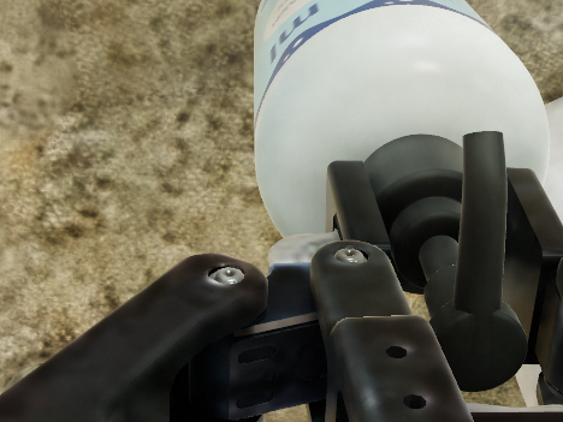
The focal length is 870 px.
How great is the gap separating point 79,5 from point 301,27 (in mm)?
147

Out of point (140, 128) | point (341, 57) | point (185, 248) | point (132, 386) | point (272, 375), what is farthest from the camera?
point (185, 248)

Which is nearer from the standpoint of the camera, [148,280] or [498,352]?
[498,352]

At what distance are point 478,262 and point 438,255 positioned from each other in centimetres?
2.7

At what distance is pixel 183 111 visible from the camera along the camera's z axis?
13.44 inches

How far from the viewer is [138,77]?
33.5cm

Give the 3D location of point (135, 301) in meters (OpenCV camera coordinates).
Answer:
(-0.019, 0.012, 0.115)

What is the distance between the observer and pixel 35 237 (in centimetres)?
36.5

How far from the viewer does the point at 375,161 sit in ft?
0.564

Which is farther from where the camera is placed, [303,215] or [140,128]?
[140,128]

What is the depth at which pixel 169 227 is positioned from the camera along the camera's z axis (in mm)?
363

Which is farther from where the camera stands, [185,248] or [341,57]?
[185,248]

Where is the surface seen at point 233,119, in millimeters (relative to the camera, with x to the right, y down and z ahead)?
(-19, -36, 343)

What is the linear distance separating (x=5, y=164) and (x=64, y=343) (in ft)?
0.285

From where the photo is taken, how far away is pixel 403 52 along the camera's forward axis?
0.176 meters

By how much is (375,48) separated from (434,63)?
0.49 inches

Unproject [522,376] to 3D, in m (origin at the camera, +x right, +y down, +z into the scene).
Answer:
(0.076, 0.052, 0.273)

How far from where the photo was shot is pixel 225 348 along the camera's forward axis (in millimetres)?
121

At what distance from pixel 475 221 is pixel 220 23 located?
0.223 m

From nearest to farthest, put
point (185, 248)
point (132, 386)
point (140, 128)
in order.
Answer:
point (132, 386) → point (140, 128) → point (185, 248)

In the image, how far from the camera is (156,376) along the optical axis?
105 mm

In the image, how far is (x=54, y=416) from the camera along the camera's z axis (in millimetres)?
94
